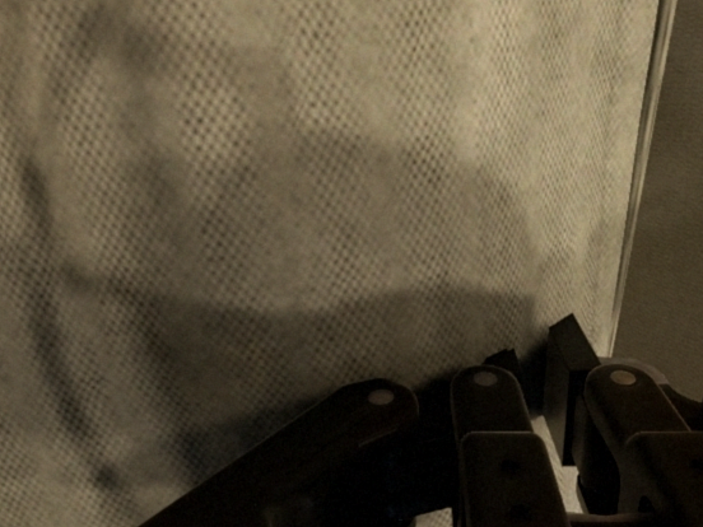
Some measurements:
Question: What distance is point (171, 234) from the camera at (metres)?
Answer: 0.11

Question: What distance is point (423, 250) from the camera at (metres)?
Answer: 0.12

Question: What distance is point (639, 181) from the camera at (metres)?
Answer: 0.16

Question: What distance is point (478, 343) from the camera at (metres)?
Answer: 0.13

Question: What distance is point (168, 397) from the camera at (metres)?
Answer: 0.12

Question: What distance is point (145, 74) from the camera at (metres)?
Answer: 0.10

